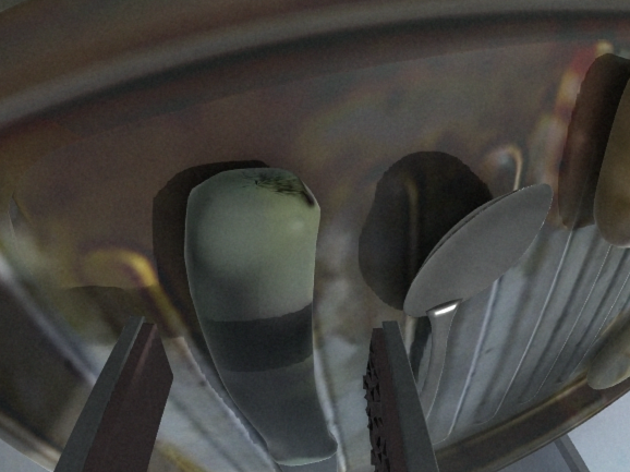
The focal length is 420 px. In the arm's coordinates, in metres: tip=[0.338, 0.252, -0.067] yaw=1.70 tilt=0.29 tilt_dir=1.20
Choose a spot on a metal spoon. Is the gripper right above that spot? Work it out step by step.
Metal spoon: pixel (444, 288)
Spot straight below the gripper: (259, 342)
Offset right in the picture ≈ 0.061 m
Offset up in the picture ≈ -0.016 m (measured parallel to the ground, though from here the point appears above the landing spot)
Picture right, in the arm's axes = (cos(yaw), sin(yaw)) = (cos(1.70), sin(1.70)) = (-0.129, 0.992)
Picture up, in the arm's axes = (-sin(yaw), cos(yaw)) = (-0.992, -0.129)
Move = offset right × picture right + offset up × picture up = 0.061 × (-0.129, 0.992) + (-0.016) × (-0.992, -0.129) = (0.008, 0.063) m
Target = tip + move = (0.338, 0.252) + (0.008, 0.063) = (0.346, 0.315) m
Length of the move = √(0.008² + 0.063²) = 0.064 m
Lined up (within 0.02 m)? 0.064 ≥ 0.02, so no
